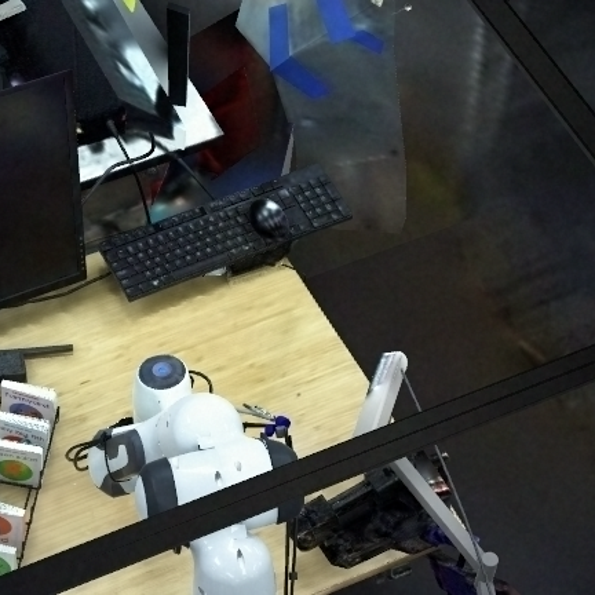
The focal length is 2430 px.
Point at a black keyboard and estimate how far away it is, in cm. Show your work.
Position in the image: (167, 259)
Endpoints: (111, 273), (337, 189)
Span in pixels = sqrt((337 - 111)**2 + (273 - 189)**2) = 241 px
True span ~ 43.3 cm
Depth = focal length * true span / span in pixels = 2430 * 43.3 / 241 = 436.6 cm
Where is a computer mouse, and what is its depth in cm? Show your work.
Position in the image: (259, 211)
Endpoints: (252, 203), (286, 237)
Span in pixels = sqrt((286 - 252)**2 + (237 - 203)**2) = 48 px
True span ~ 8.5 cm
Depth = focal length * true span / span in pixels = 2430 * 8.5 / 48 = 430.3 cm
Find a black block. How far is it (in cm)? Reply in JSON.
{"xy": [15, 368], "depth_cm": 397.6}
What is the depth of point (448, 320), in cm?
508.6
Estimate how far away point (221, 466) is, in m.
3.056
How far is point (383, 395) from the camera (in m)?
3.437
